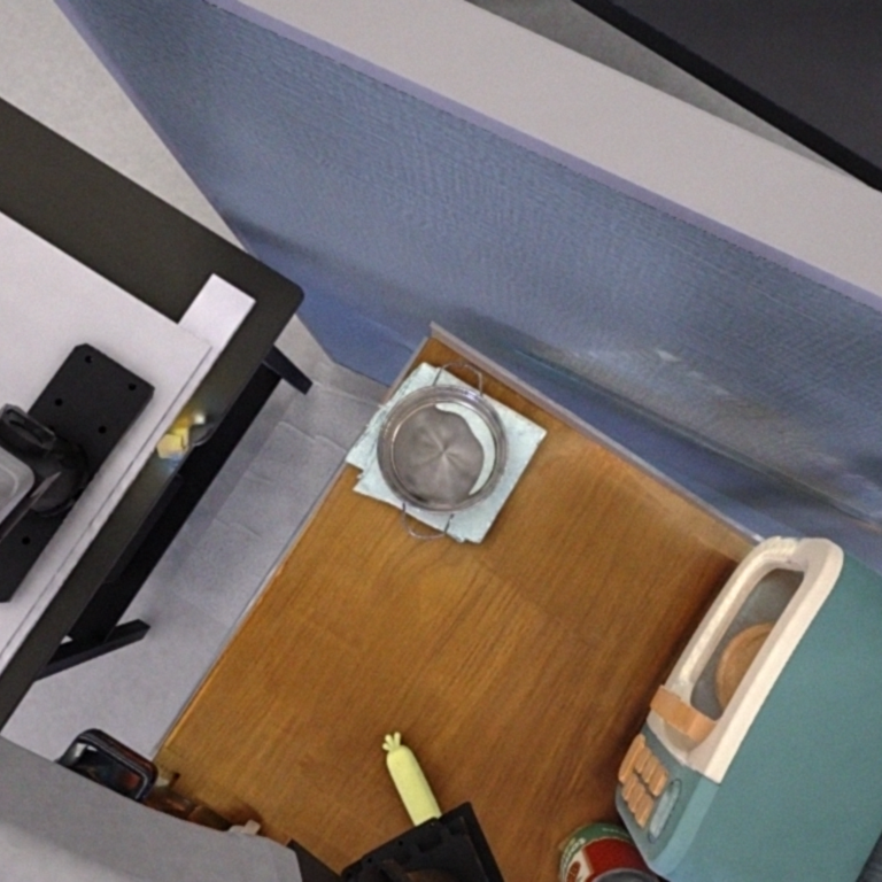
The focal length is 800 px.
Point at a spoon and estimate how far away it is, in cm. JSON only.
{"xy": [414, 794], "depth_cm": 59.7}
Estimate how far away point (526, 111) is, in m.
0.320
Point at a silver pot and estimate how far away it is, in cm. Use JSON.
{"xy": [416, 435], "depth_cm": 62.9}
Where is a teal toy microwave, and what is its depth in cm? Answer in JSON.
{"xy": [803, 678], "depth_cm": 48.5}
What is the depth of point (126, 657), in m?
1.267
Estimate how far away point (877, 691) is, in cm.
48.6
